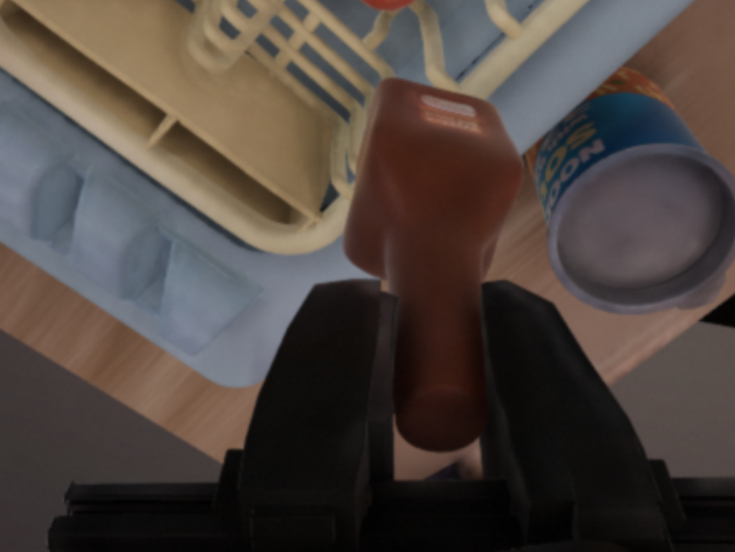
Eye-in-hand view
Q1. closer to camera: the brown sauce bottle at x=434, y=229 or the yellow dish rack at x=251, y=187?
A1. the brown sauce bottle

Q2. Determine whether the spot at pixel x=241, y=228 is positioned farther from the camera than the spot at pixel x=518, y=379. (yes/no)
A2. yes

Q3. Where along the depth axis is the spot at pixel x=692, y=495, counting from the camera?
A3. approx. 10.9 cm

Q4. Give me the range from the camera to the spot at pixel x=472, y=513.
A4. approx. 11.1 cm

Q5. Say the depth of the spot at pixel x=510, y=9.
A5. approx. 24.5 cm

